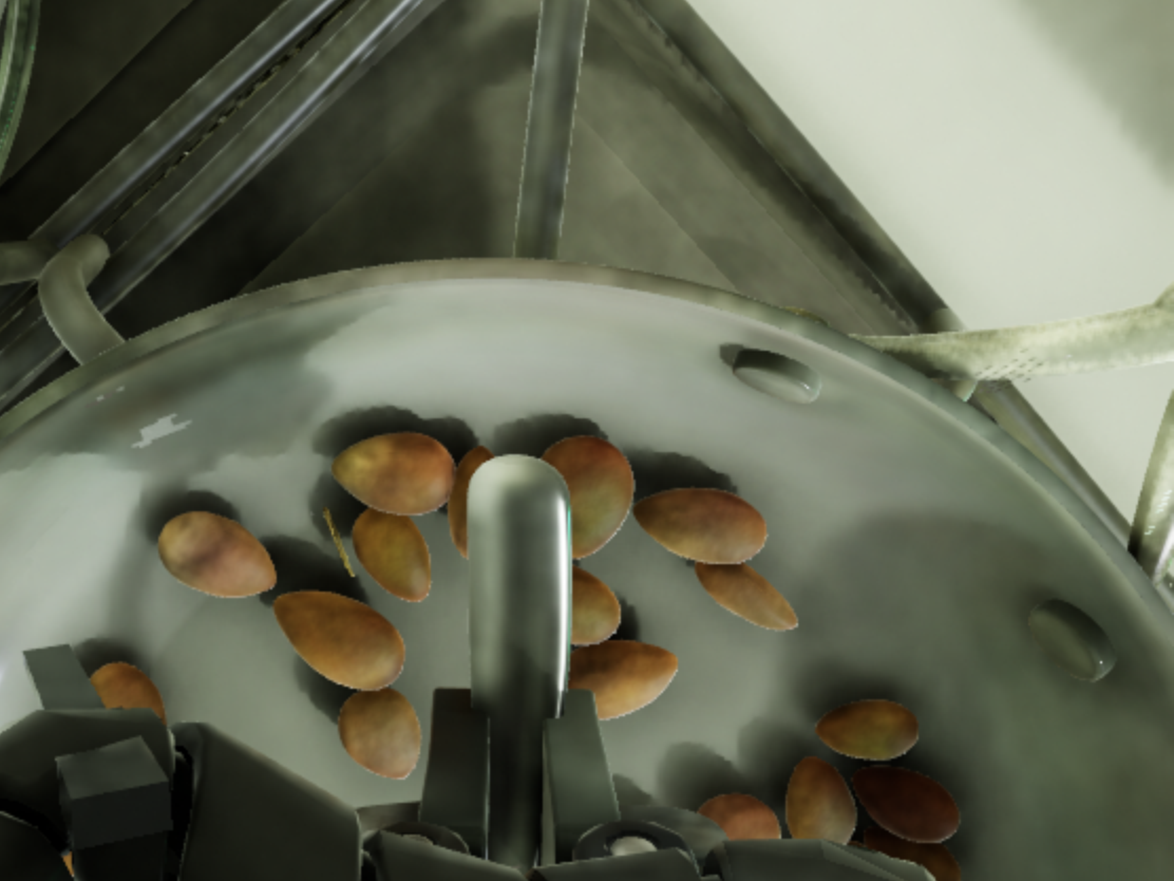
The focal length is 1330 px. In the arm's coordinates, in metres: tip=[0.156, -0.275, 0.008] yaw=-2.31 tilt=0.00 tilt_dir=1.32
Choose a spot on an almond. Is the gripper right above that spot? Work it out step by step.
Almond: at (841, 727)
Where the gripper would land: (514, 648)
Gap right in the image ≈ 0.050 m
Gap up in the image ≈ -0.010 m
Image right, in the arm's axes = (cos(yaw), sin(yaw)) = (cos(-2.31), sin(-2.31)) = (-0.674, -0.739)
Image up, in the arm's axes = (-sin(yaw), cos(yaw)) = (0.739, -0.674)
Move = gap right * image right + gap up * image up = 0.050 * (-0.674, -0.739) + (-0.010) * (0.739, -0.674) = (-0.041, -0.030) m
Goal = tip + move = (0.156, -0.275) + (-0.041, -0.030) = (0.115, -0.305) m
Length of the move = sqrt((-0.041)^2 + (-0.030)^2) = 0.051 m
Lined up (within 0.02 m)? 0.051 >= 0.02, so no
